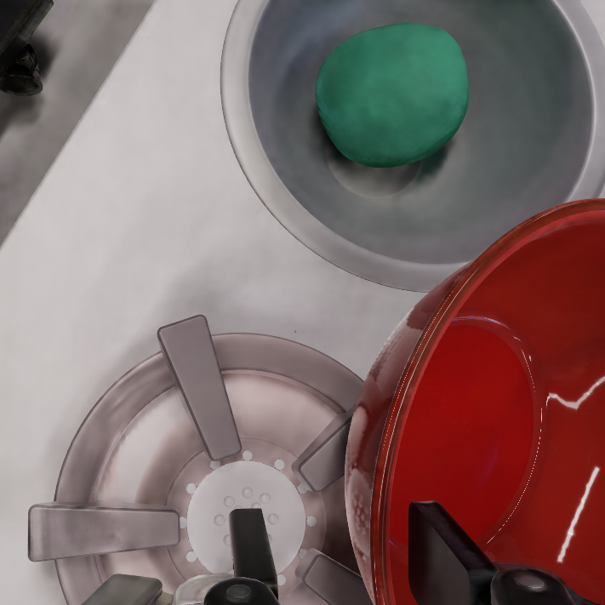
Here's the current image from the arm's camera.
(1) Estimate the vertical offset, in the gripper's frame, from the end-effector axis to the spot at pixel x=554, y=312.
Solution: 44 mm up
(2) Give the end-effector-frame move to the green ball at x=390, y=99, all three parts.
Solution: 48 mm right, 125 mm up, 142 mm forward
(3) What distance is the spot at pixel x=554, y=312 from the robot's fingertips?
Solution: 132 mm
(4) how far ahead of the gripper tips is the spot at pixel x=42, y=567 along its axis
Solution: 76 mm
